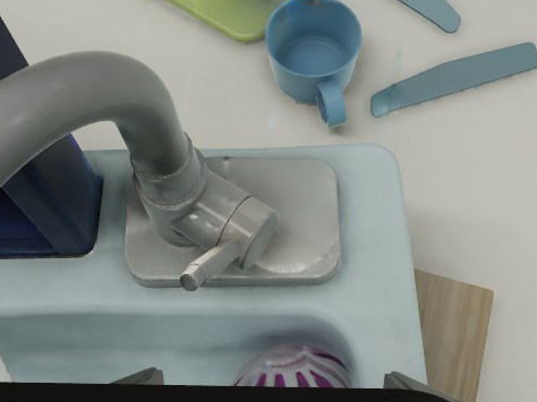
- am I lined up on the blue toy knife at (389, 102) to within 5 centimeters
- No.
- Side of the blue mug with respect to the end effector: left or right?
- Right.
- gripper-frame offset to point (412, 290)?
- Right: 5.5 centimeters, down: 8.9 centimeters, forward: 12.4 centimeters.
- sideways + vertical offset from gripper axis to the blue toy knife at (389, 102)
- Right: 6.5 centimeters, down: 9.8 centimeters.
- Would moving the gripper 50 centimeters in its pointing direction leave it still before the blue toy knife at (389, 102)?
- No.
